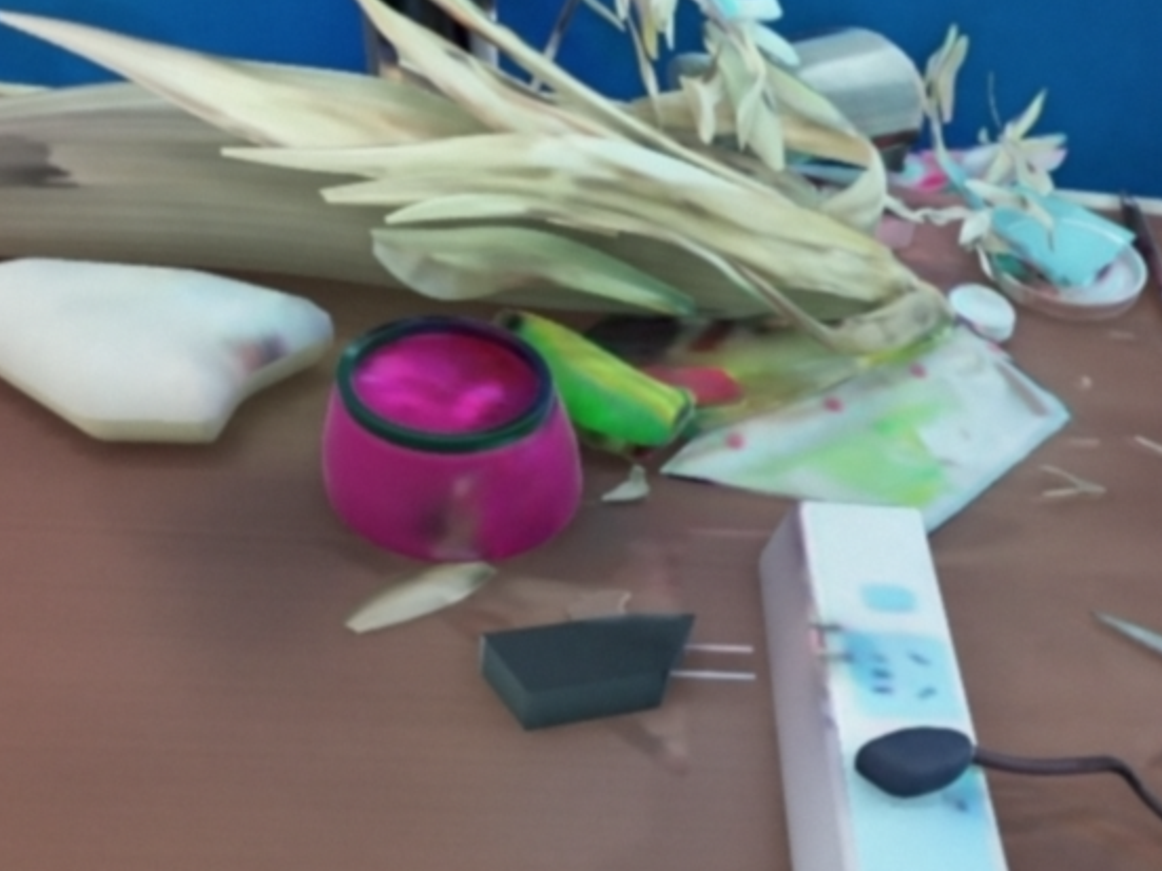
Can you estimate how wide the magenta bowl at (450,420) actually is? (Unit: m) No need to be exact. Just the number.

0.09

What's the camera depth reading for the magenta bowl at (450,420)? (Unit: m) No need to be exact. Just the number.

0.43

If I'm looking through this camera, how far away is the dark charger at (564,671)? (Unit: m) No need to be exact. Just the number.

0.40

